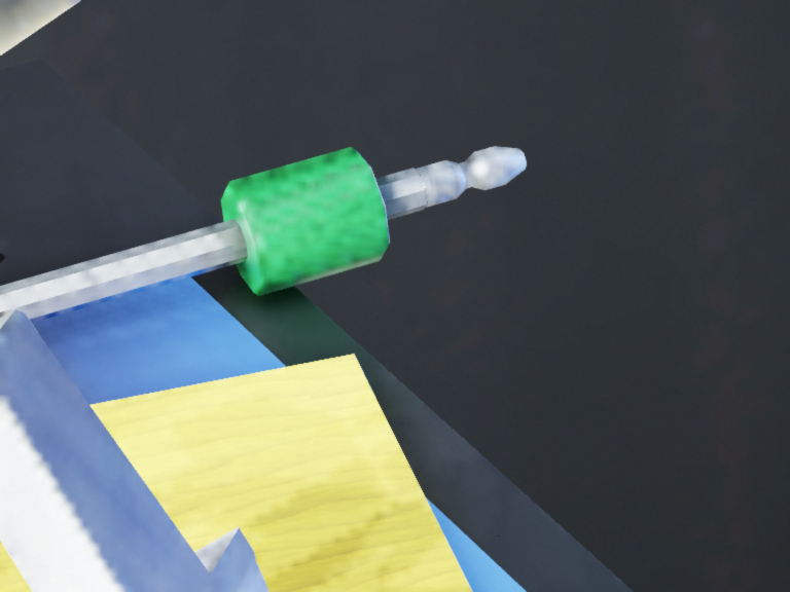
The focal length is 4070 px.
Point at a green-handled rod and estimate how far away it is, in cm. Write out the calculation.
Location: (264, 210)
Edges: (245, 176), (278, 290)
Size in the image = sqrt((278 - 245)^2 + (290 - 176)^2) = 119 px
Physical size ≈ 2.0 cm
Depth = focal length * physical size / size in the image = 4070 * 2.0 / 119 = 68.4 cm
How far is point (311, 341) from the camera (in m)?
0.687
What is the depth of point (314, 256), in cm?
69.5
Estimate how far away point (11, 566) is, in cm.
62.3
